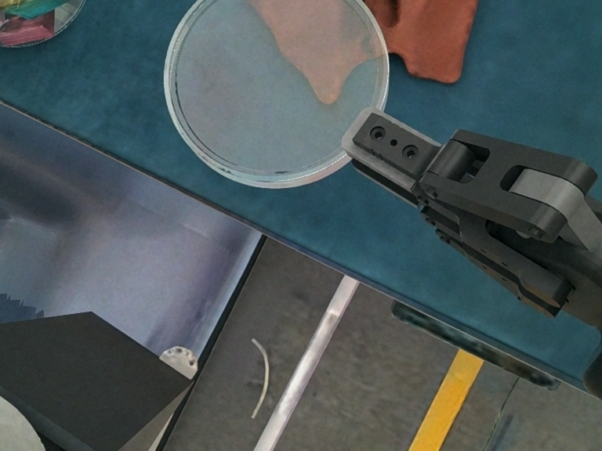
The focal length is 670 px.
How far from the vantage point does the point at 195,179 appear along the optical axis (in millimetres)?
424

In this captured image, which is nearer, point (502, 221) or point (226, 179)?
point (502, 221)

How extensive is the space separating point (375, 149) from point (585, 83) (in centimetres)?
23.2

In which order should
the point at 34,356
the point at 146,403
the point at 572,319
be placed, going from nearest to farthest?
the point at 572,319 → the point at 34,356 → the point at 146,403

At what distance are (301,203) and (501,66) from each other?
0.157 metres

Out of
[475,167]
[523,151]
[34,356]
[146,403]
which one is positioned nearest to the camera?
[523,151]

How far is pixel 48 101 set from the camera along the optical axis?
429 millimetres

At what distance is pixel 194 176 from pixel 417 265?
152 millimetres

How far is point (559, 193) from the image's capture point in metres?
0.199

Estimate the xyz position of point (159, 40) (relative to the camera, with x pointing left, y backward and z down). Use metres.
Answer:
(0.092, -0.432, -0.120)

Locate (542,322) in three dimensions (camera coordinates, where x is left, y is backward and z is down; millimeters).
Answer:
(-151, -416, 60)

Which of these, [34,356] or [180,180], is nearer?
[180,180]

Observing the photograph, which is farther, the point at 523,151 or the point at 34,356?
the point at 34,356

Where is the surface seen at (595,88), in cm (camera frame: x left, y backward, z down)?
(-18.9, -42.9, -8.8)

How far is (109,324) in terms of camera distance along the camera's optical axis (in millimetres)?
742

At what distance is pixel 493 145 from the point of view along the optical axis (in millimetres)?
226

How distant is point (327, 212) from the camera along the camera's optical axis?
16.63 inches

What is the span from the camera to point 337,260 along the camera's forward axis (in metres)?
0.420

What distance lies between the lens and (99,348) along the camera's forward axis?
63.2 centimetres

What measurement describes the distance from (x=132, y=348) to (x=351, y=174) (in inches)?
15.28

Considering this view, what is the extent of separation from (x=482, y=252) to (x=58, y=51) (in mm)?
313

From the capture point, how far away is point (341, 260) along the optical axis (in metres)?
0.420

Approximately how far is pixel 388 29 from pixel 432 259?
5.81 inches
